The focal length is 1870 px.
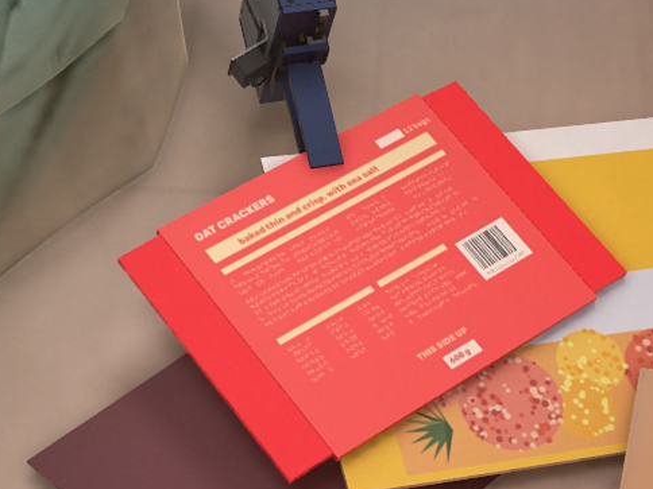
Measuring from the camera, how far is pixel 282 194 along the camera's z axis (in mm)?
1433

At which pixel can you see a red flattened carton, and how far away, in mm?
(389, 233), 1430 mm

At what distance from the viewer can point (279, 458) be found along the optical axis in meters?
1.313

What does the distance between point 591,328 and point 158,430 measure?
33.7 cm

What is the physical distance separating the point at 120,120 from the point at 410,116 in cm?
23.2

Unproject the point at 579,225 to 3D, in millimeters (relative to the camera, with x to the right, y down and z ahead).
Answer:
(199, -15, 1466)

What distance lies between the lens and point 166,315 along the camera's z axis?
4.465 feet

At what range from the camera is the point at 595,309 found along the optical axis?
1.435 m

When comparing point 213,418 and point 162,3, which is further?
point 162,3

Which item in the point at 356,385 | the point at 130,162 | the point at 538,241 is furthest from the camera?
the point at 130,162

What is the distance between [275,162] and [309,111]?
48 millimetres

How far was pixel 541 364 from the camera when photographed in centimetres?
140.0

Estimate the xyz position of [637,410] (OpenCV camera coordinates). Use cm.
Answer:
(23.1, 12.3, 138.3)

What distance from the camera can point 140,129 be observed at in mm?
1530

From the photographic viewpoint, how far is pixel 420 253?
1.424 meters

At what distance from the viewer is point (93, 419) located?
1402 millimetres

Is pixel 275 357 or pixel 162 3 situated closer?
pixel 275 357

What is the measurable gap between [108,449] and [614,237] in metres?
0.428
